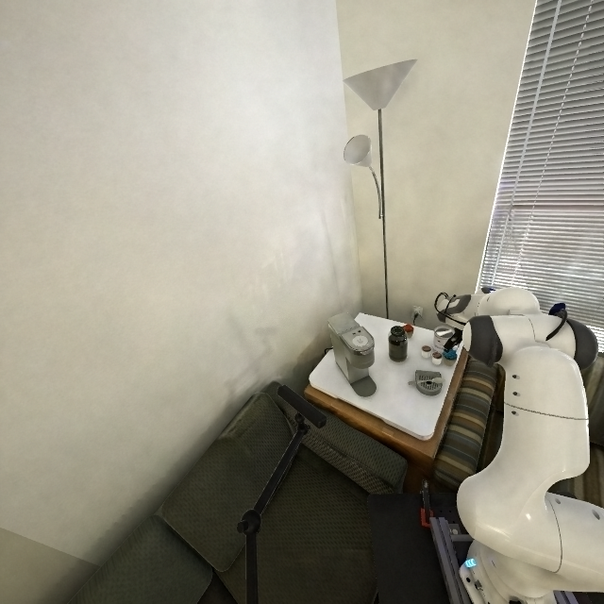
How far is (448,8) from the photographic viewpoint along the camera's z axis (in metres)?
1.029

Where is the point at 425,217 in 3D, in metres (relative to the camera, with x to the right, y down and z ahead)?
(0.709, -0.486, 1.517)

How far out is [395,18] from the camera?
44.60 inches

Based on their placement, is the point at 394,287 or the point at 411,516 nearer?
the point at 411,516

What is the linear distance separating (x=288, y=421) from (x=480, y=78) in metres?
1.709

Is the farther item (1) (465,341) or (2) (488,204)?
(2) (488,204)

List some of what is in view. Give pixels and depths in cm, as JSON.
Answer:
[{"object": "floor lamp", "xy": [377, 96], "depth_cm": 100.8}, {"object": "dark jar", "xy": [398, 348], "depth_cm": 126.4}, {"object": "gray coffee maker", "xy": [353, 344], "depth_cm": 106.2}]

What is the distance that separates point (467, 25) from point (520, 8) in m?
0.163

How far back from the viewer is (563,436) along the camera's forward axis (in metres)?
0.414

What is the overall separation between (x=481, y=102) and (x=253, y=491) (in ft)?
6.176

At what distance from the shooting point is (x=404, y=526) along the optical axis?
780mm

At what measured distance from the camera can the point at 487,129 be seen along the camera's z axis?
1.157 m

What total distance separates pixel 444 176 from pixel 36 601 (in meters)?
2.285

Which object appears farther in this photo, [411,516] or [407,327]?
[407,327]

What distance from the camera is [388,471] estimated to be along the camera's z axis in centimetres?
99.3

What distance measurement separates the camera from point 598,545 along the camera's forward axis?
385 millimetres

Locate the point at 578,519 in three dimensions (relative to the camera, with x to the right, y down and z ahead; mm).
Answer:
(429, 337, 408)

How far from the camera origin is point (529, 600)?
0.508 meters
